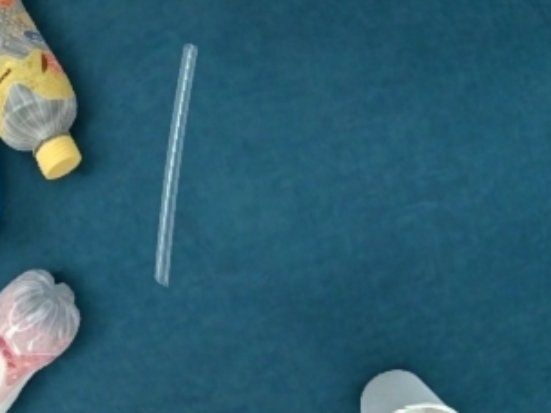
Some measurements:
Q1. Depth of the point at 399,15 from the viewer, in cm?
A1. ~31.2 cm.

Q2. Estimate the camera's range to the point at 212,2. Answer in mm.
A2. ~320 mm.

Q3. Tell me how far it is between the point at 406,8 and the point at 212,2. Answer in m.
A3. ~0.152 m.

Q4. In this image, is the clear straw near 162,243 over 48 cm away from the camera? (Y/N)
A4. N.

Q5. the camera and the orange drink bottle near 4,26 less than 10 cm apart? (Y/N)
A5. N.

